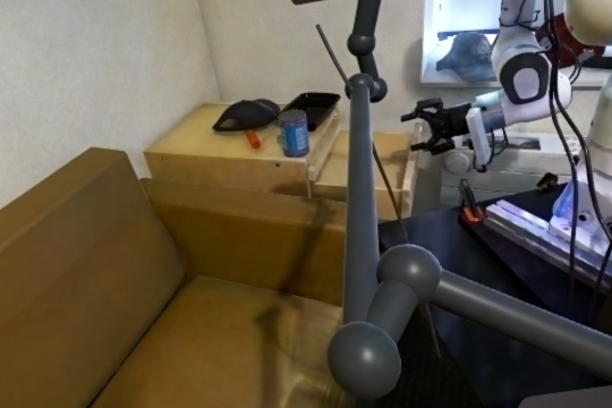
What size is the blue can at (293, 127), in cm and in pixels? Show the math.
True size ~ 13.1 cm
Edge pixels: (291, 110), (298, 157)
Size in the image = sqrt((298 - 291)**2 + (157 - 110)**2) = 48 px
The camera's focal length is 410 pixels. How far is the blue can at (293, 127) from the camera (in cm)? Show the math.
Distance from the camera = focal length * true size / size in the image = 410 * 13.1 / 48 = 111.9 cm
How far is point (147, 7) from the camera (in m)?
1.285
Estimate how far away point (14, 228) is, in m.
0.842
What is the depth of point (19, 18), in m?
0.931
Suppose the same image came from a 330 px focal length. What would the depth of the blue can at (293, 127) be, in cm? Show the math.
Distance from the camera = focal length * true size / size in the image = 330 * 13.1 / 48 = 90.1 cm
